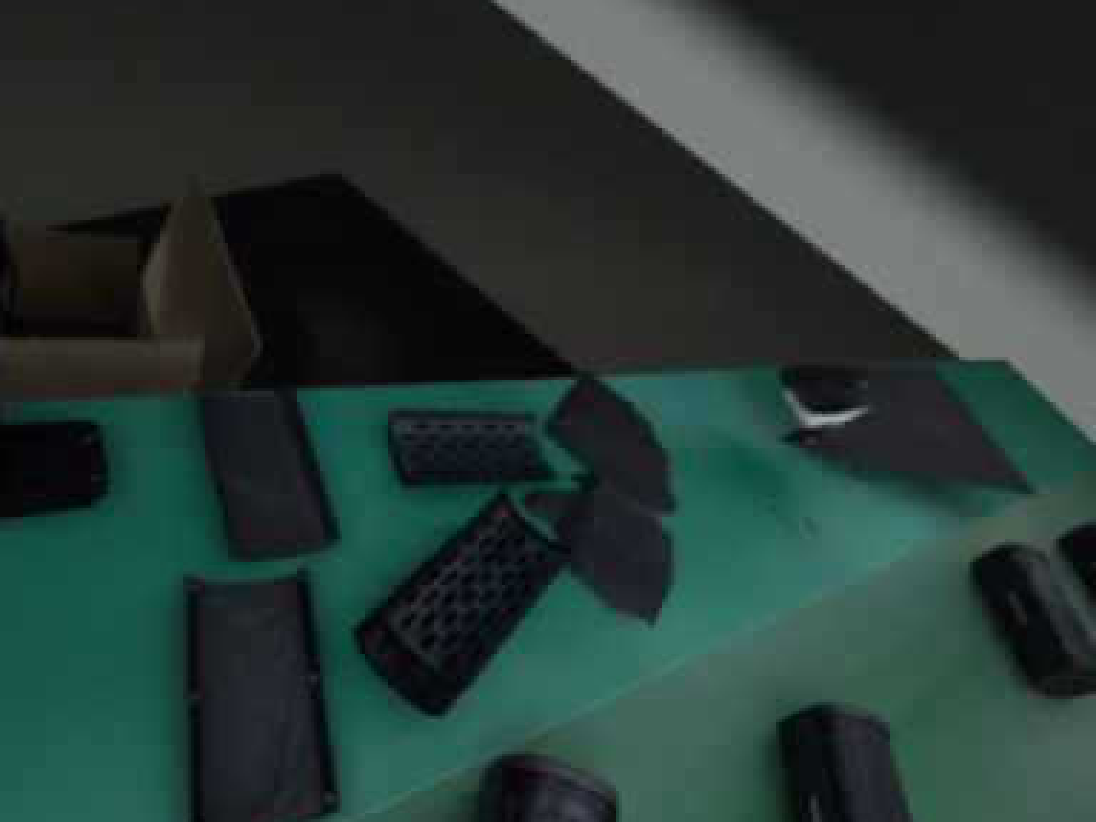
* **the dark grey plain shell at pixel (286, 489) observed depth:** 591 mm.
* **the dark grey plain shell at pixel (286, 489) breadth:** 90 mm.
